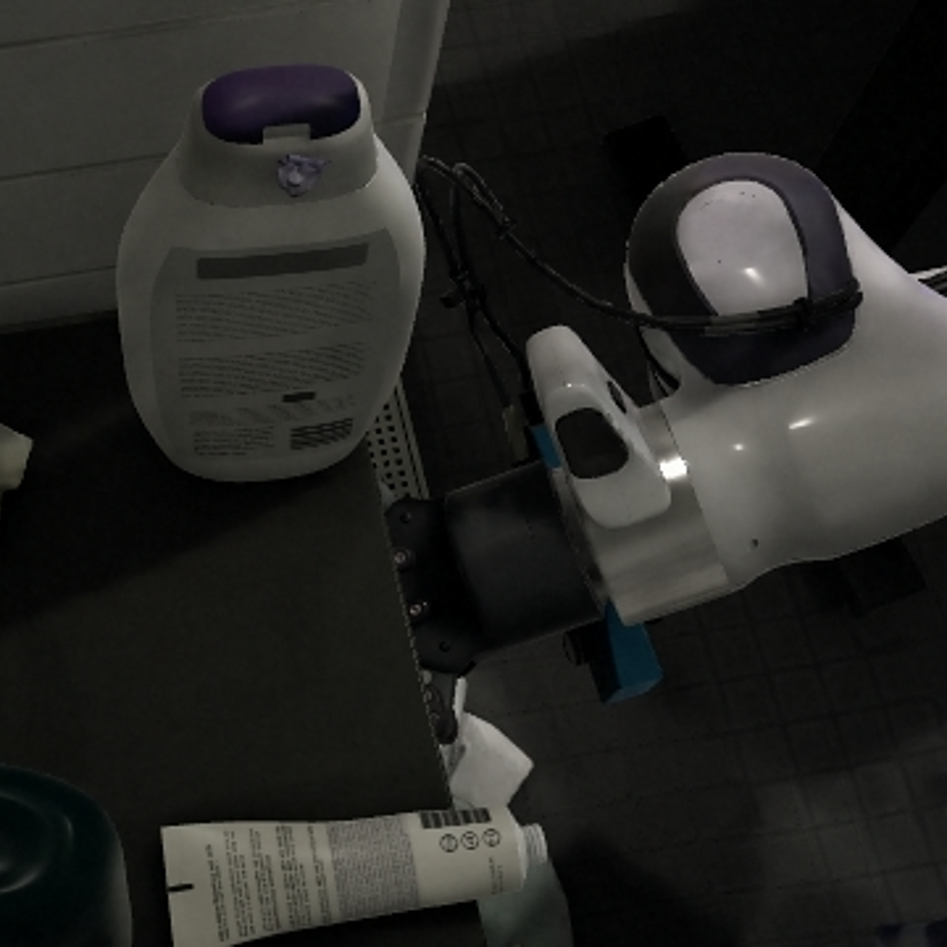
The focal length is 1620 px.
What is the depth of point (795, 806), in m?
1.545
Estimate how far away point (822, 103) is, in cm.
184.5
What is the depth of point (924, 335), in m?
0.648
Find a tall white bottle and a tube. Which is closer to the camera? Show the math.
Tall white bottle: pixel (311, 264), depth ≈ 51.2 cm
Tube: pixel (430, 850), depth ≈ 57.1 cm
Compare the depths: 51.2 < 57.1
Closer to the camera: tall white bottle
